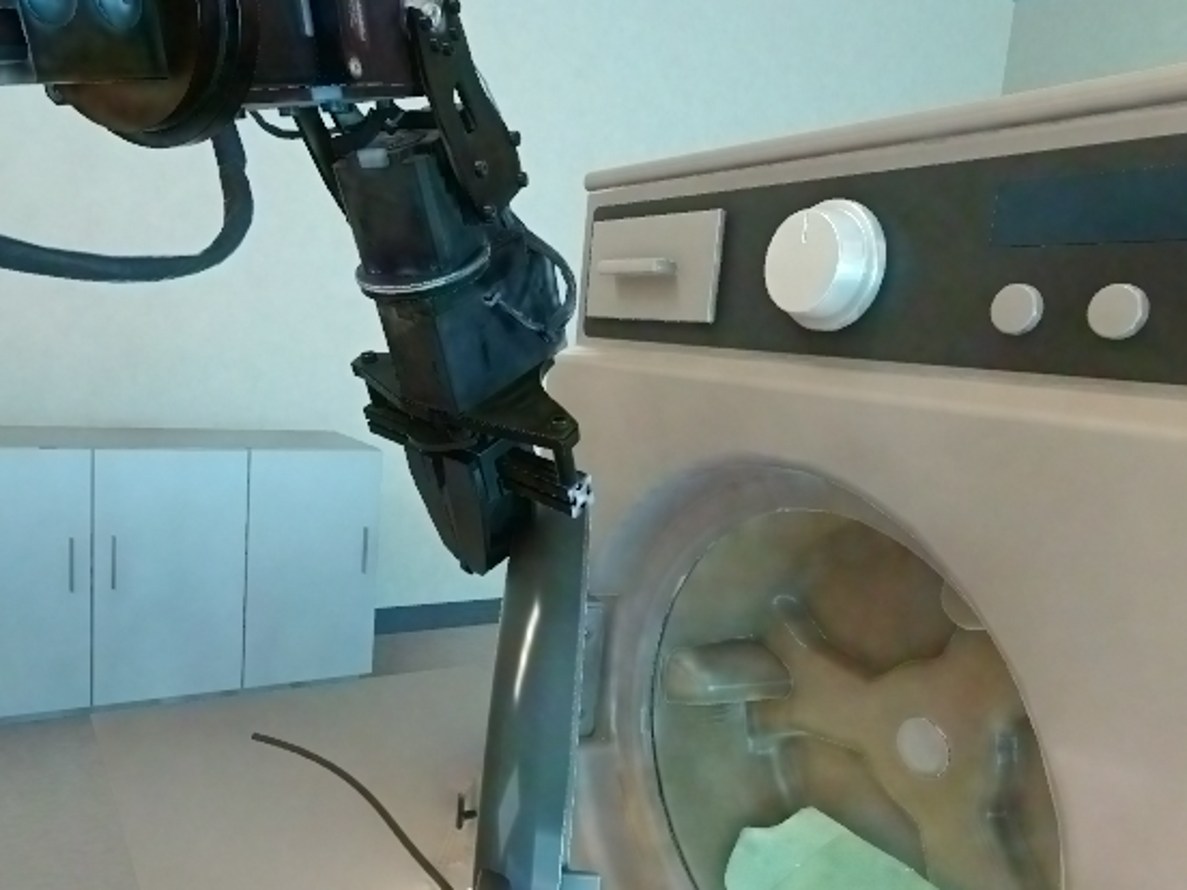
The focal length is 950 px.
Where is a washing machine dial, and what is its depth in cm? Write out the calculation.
Position in the image: (824, 248)
Endpoints: (825, 202), (825, 330)
Size in the image = 330 - 202 = 128 px
Physical size: about 5.0 cm
Distance from the camera = focal length * physical size / size in the image = 950 * 5.0 / 128 = 37.1 cm
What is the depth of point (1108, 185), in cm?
28.4
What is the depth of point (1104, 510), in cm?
27.2
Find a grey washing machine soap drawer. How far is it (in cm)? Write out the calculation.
Position in the image: (674, 259)
Endpoints: (653, 319), (658, 215)
Size in the image = sqrt((658 - 653)^2 + (319 - 215)^2) = 104 px
Physical size: about 5.0 cm
Distance from the camera = focal length * physical size / size in the image = 950 * 5.0 / 104 = 45.7 cm
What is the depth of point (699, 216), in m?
0.435
